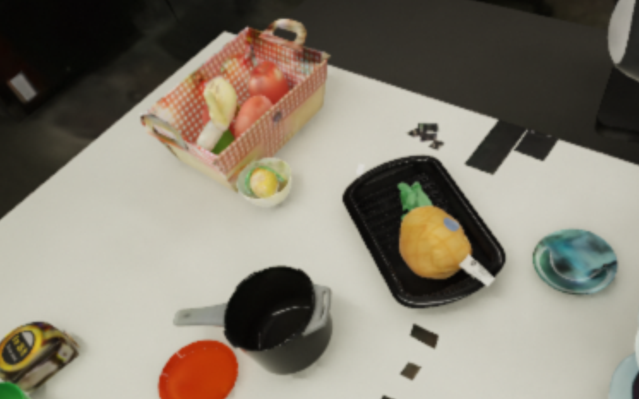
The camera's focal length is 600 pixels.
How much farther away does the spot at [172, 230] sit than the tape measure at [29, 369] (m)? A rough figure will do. Close to 0.16 m.
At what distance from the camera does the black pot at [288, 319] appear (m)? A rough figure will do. Maybe 0.77 m.
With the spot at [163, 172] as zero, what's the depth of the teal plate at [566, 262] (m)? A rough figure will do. Approximately -0.29 m.
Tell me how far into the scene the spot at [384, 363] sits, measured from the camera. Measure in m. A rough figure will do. That's 0.70 m.
